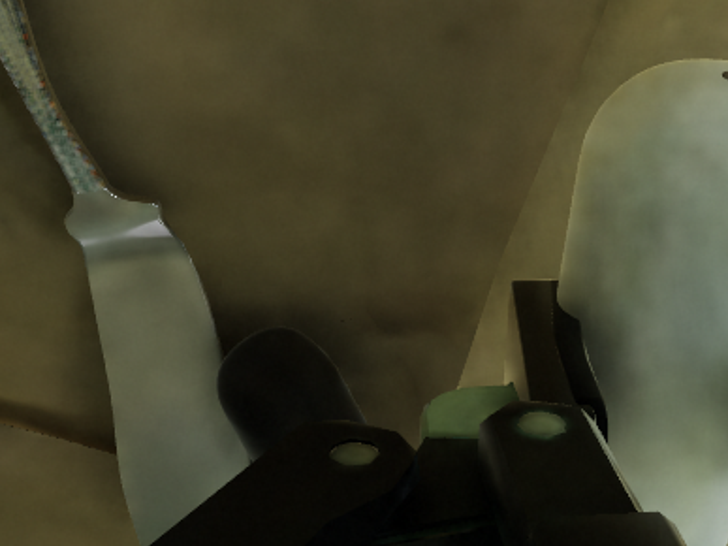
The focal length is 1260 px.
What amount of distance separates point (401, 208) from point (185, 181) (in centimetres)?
3.2

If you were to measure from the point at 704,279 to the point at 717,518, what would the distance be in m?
0.045

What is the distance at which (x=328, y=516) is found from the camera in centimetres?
10.8

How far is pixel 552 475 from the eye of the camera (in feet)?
0.370

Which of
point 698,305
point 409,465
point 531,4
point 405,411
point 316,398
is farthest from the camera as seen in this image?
point 405,411

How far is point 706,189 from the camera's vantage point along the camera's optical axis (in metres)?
0.132

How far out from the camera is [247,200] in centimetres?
18.9

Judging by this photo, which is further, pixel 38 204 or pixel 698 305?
pixel 38 204

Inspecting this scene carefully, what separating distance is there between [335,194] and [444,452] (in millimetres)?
67

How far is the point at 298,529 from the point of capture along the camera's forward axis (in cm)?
10.6

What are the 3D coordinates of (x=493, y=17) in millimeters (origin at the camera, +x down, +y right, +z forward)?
(-33, 17, 165)

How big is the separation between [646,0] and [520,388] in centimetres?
5.7

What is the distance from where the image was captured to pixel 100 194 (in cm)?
18.5

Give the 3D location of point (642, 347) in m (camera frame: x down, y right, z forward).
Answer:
(0.009, 0.033, 0.148)

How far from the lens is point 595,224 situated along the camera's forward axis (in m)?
0.140

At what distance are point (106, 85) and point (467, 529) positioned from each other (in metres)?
0.090

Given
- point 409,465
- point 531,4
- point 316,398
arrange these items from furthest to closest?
1. point 316,398
2. point 531,4
3. point 409,465

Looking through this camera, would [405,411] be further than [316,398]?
Yes

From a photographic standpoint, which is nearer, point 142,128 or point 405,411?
point 142,128

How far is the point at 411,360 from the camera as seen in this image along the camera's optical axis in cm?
21.0

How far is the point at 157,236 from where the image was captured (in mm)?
194

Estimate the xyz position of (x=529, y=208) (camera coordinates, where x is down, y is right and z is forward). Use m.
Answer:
(-0.010, 0.025, 0.190)

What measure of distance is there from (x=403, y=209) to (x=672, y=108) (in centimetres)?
6.4
